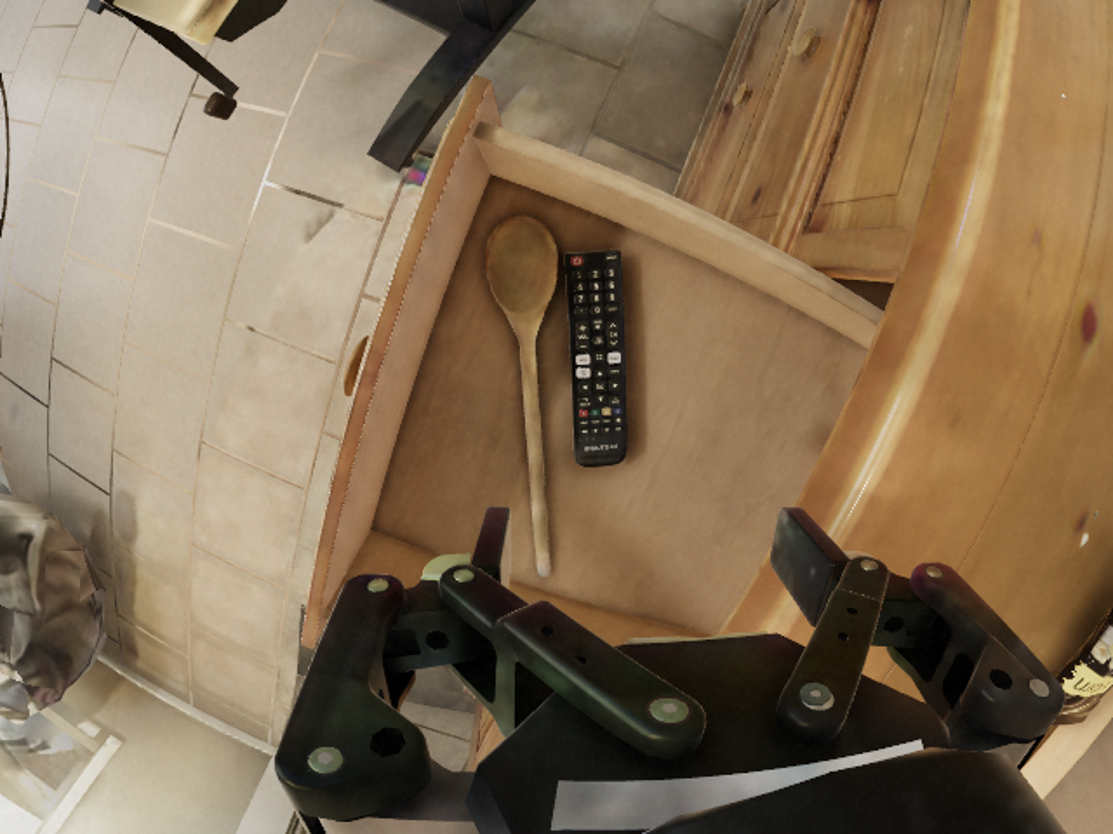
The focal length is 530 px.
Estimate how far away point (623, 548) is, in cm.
47.0
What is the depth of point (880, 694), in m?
0.074
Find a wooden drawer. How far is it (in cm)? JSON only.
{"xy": [734, 132], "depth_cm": 70.0}
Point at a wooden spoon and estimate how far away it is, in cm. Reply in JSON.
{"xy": [526, 294], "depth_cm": 39.5}
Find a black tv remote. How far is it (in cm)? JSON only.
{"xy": [588, 291], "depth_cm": 38.3}
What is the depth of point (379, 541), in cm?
44.6
